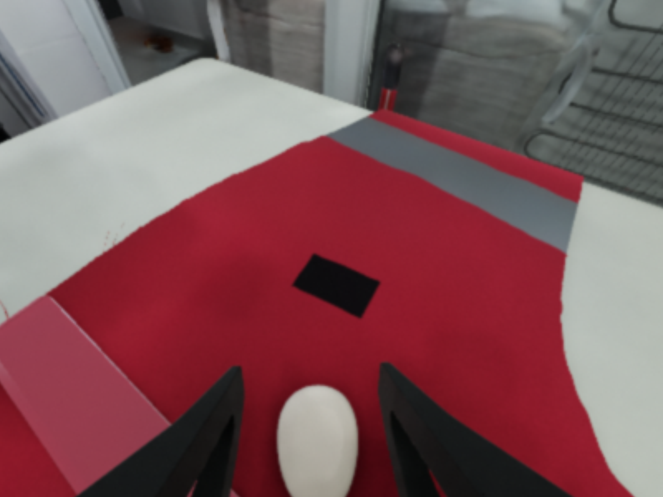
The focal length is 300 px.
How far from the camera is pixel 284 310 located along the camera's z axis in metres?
0.154

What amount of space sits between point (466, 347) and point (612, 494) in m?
0.064

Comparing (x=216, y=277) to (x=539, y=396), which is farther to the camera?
(x=216, y=277)

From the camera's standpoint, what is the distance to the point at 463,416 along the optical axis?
5.10 inches

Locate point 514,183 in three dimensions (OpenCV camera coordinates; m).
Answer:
(0.127, -0.046, 0.223)

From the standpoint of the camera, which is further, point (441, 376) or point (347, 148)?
point (347, 148)

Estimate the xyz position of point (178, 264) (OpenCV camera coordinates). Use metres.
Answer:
(-0.090, 0.009, 0.167)

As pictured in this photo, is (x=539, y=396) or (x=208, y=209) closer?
(x=539, y=396)

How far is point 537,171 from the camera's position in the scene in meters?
0.232

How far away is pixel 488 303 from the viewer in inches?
6.41

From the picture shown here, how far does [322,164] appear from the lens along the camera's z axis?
0.748ft

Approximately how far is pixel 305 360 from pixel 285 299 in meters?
0.034

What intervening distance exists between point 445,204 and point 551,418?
0.411 feet

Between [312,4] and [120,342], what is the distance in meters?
0.511

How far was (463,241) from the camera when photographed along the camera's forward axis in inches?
7.41

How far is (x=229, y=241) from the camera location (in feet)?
0.589

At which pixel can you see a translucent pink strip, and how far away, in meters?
(30, 366), 0.126 meters

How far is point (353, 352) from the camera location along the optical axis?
0.143 metres
